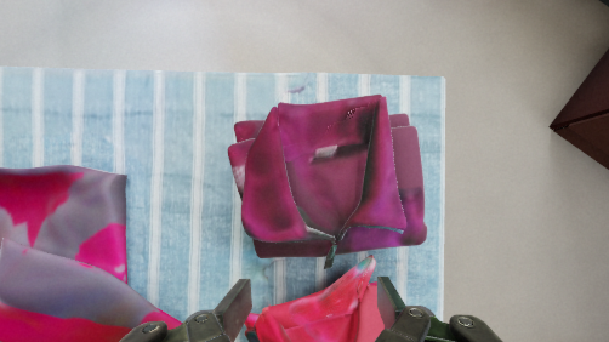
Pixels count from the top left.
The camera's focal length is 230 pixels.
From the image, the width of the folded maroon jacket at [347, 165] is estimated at 23.4 cm.
